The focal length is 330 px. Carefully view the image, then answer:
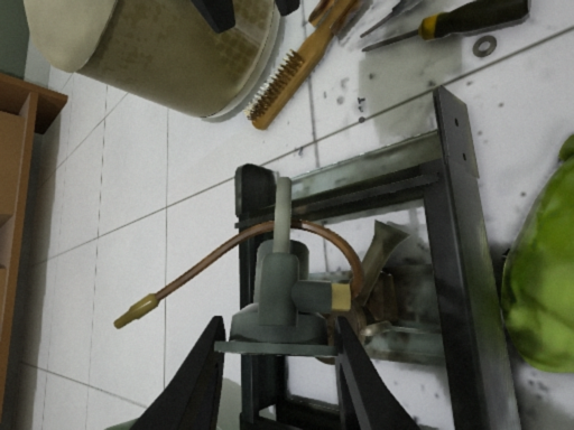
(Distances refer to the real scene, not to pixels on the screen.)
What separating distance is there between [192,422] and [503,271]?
28.3cm

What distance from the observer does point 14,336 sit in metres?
1.43

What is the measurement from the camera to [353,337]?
107mm

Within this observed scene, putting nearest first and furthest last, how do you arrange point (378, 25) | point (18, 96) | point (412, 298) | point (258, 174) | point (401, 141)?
point (412, 298), point (401, 141), point (378, 25), point (258, 174), point (18, 96)

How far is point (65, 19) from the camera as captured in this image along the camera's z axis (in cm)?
36.6

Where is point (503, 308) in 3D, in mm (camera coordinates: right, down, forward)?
(179, 77, 274)

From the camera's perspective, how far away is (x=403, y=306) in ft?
1.08

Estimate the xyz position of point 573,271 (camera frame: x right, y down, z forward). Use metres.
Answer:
(0.200, 0.040, 0.233)

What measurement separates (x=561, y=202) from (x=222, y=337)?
25.3 cm

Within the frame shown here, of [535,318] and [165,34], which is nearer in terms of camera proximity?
[535,318]

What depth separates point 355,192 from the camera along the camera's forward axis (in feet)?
1.02

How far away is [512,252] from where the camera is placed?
27.0 cm

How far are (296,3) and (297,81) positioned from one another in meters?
0.35

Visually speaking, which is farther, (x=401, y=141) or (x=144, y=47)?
(x=144, y=47)

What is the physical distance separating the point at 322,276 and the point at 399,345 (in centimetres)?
11.2

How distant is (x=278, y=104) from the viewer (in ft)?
1.61

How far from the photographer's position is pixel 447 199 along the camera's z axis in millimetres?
257
